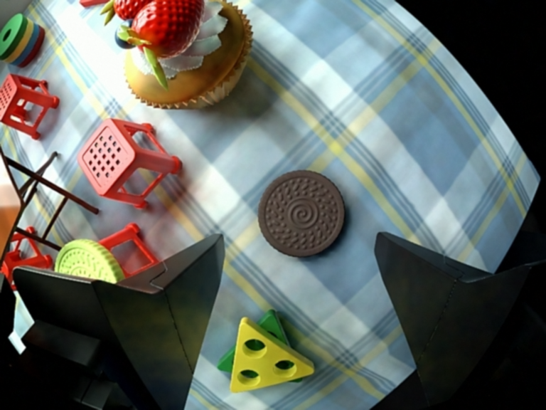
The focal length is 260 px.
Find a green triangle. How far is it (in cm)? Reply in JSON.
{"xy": [271, 325], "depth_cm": 13.5}
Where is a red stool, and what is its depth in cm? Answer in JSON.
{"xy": [109, 189], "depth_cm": 10.3}
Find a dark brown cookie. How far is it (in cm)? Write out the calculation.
Location: (297, 213)
Edges: (261, 231), (341, 196)
Size in the image = sqrt((341 - 261)^2 + (231 - 196)^2) = 87 px
Physical size: about 4.5 cm
Depth = focal length * physical size / size in the image = 260 * 4.5 / 87 = 13.4 cm
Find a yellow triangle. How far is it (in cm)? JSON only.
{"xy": [258, 359], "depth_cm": 12.8}
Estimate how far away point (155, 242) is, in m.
0.144
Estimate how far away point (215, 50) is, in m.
0.100
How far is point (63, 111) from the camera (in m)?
0.143
